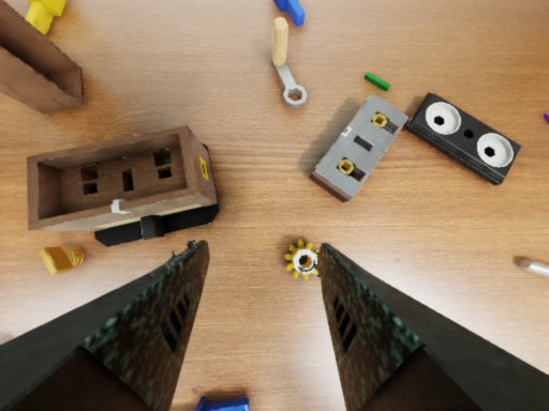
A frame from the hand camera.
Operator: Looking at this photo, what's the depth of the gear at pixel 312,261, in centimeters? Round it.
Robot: 17
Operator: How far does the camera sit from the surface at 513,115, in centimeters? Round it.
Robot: 23
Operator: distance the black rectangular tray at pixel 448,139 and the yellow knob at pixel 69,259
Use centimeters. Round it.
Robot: 43
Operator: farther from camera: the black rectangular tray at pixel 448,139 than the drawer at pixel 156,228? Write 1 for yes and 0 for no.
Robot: 1
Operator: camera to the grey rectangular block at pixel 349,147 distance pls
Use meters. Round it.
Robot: 0.18
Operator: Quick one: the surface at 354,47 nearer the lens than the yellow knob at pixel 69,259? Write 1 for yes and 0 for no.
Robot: 0
